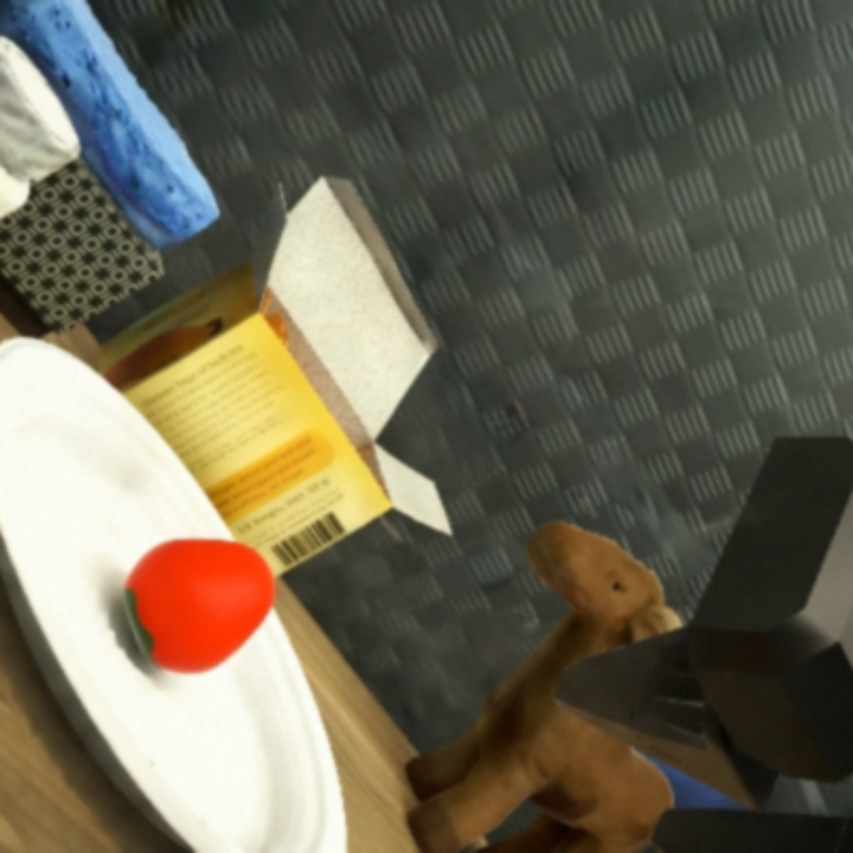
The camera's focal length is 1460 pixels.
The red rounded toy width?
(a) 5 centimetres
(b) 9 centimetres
a
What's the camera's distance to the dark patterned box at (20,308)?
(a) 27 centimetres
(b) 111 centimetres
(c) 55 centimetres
c
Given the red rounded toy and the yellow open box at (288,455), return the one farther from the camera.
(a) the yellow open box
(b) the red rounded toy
a
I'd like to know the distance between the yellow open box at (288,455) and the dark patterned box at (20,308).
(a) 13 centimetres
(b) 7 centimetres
a
